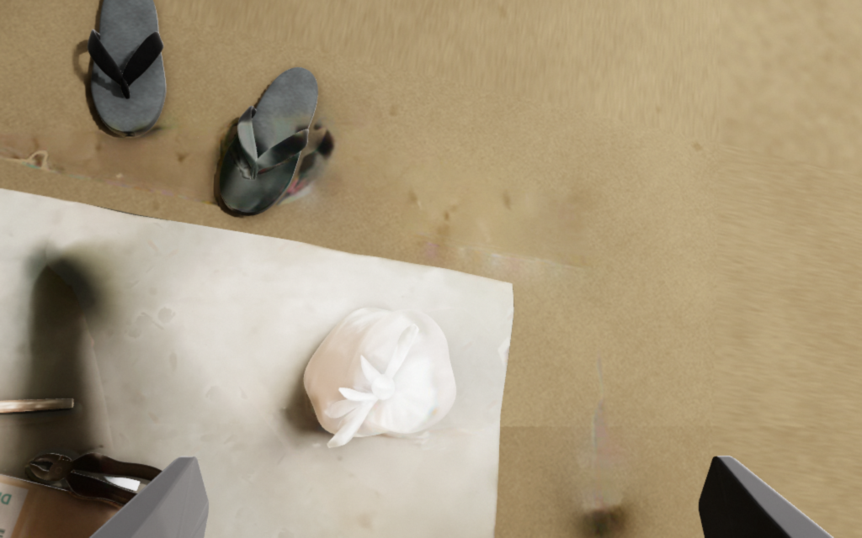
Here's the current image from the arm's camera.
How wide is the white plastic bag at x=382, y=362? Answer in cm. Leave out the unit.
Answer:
17.7
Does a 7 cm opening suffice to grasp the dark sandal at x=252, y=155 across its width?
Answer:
No.
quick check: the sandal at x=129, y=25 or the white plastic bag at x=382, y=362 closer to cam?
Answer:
white plastic bag
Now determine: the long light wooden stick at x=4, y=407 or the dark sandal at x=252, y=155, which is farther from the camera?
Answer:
dark sandal
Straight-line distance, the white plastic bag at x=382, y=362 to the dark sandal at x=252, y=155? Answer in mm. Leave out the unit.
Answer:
433
